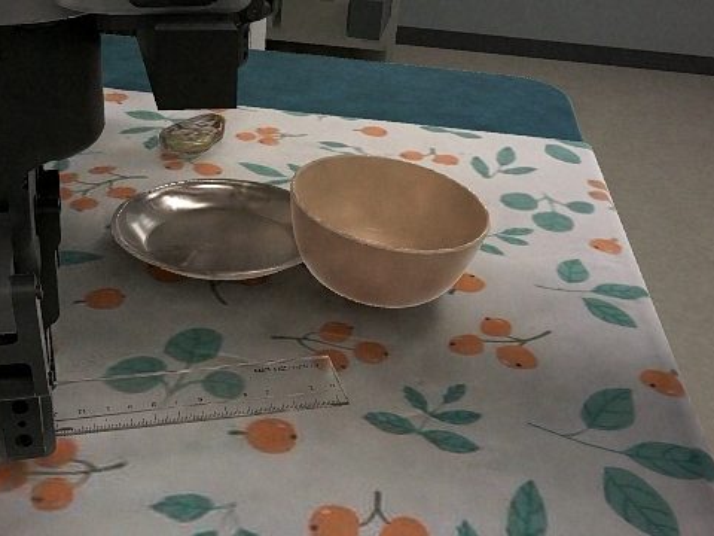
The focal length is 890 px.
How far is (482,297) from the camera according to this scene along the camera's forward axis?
1.826ft

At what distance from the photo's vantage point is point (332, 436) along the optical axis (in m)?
0.42

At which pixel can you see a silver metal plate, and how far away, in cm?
[261, 235], 59.9 cm

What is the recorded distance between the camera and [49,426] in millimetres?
342

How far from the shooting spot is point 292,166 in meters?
0.71

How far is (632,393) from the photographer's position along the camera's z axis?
18.90 inches

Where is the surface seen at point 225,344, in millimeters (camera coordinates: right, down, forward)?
(-72, 42, 483)

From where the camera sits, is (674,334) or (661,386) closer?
(661,386)

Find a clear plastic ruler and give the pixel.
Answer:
(122, 392)

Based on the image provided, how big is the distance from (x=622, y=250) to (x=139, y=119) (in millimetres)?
423

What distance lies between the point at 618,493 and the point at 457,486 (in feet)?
0.24

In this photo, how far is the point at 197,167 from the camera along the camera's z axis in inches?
27.35

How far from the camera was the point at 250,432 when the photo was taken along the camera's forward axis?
42.1cm

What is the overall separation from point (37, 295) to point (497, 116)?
0.66 meters

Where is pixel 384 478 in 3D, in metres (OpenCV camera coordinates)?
(0.012, 0.095, 0.402)

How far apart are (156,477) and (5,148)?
0.571 feet

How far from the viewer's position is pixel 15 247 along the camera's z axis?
286 millimetres

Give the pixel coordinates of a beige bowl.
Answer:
(399, 218)

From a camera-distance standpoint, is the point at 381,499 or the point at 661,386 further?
the point at 661,386

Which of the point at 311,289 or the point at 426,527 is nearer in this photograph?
the point at 426,527
